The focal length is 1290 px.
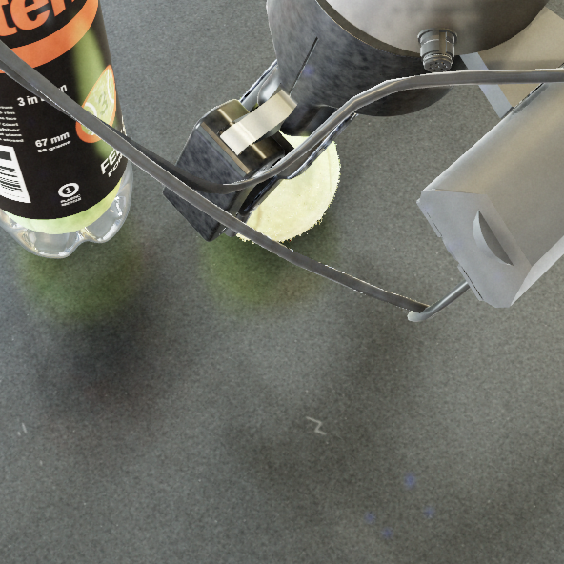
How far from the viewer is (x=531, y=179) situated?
0.383 meters

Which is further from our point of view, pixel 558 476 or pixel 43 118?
pixel 558 476

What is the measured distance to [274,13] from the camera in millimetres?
436

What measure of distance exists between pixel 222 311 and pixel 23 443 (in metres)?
0.110

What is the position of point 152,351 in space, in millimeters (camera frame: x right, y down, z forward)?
(-60, 32, 596)

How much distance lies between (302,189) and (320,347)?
74 mm

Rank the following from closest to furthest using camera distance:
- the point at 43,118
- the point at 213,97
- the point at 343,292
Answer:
the point at 43,118 → the point at 343,292 → the point at 213,97

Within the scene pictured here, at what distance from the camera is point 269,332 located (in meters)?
0.600

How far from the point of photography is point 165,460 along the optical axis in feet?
1.860

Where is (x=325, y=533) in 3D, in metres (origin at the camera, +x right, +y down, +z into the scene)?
(0.018, 0.107, 0.548)

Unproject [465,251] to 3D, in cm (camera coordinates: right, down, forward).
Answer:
(5.5, -0.9, 38.7)

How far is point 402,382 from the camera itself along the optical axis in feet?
1.919

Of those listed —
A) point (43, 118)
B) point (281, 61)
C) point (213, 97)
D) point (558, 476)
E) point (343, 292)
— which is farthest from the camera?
point (213, 97)

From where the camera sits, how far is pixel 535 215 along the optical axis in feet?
1.256

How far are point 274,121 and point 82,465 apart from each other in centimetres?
19.7

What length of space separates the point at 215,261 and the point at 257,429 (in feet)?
0.299

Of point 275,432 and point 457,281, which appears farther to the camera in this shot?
point 457,281

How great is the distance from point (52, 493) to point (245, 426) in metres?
0.089

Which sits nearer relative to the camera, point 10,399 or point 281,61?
point 281,61

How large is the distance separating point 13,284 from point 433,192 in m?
0.295

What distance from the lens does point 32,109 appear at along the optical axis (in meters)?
0.517

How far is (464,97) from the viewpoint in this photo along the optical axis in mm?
671

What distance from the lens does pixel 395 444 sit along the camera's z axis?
569mm
